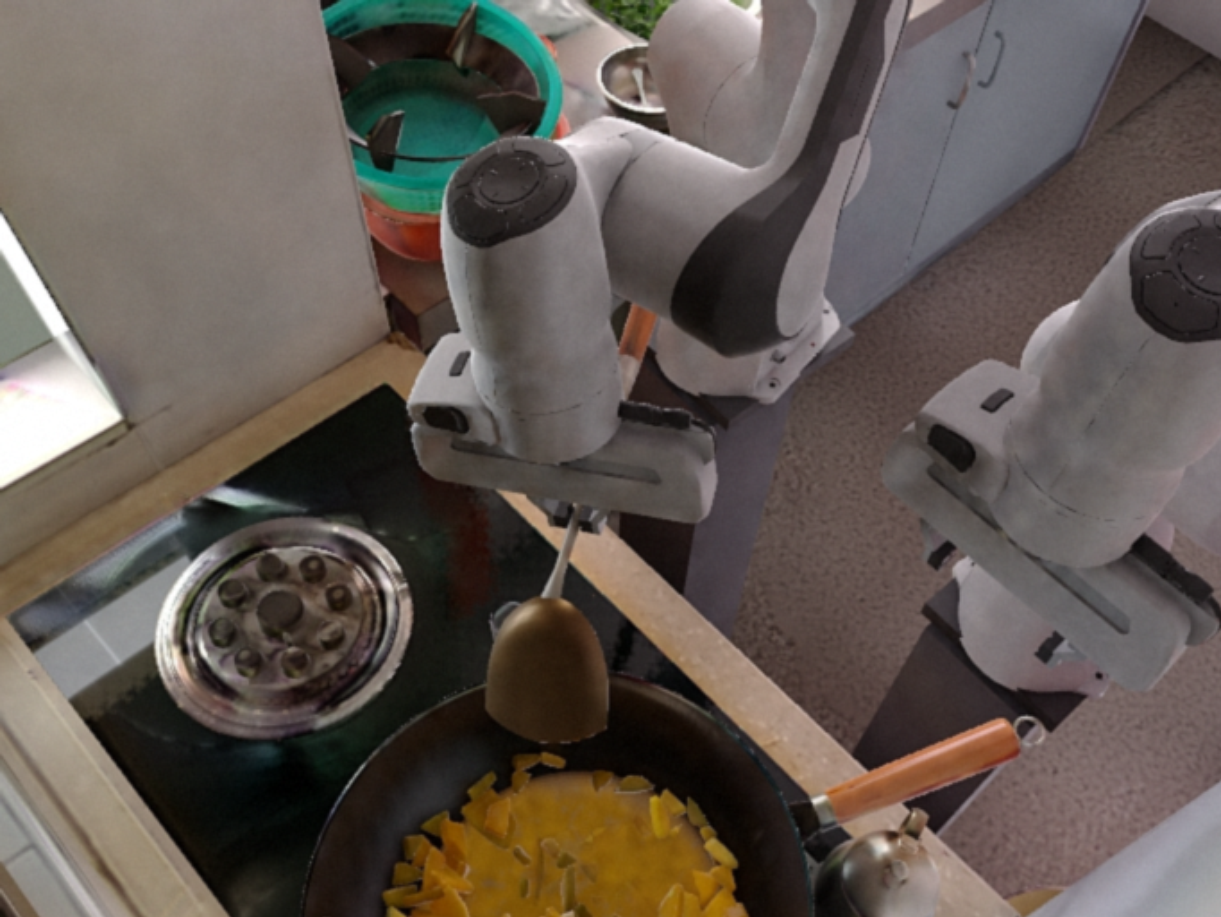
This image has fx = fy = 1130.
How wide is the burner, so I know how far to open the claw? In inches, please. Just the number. 9.1
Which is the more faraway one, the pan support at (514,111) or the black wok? pan support
